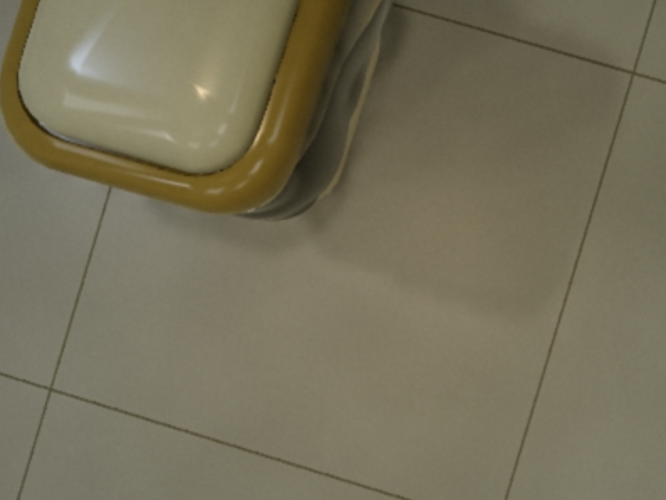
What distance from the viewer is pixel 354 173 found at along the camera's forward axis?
80.9 centimetres

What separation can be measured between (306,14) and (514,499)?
64.9 cm

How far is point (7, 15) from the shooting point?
2.841 feet

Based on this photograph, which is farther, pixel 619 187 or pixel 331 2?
pixel 619 187

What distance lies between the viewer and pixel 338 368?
807 millimetres

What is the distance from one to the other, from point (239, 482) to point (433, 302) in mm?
339

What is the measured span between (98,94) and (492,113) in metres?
0.536

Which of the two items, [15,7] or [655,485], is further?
[15,7]

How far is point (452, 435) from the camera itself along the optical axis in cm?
78.9

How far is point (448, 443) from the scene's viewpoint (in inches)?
31.07

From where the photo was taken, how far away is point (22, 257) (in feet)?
2.815

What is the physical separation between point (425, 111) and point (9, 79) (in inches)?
19.95

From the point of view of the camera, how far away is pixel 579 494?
2.522 ft

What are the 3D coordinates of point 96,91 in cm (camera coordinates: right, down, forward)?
(-13.6, -9.2, 38.3)

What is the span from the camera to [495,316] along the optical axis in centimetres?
78.5

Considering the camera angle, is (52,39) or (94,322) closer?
(52,39)

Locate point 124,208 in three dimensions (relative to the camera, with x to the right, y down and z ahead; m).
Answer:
(-0.265, -0.053, 0.843)

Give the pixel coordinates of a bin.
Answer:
(257, 61)
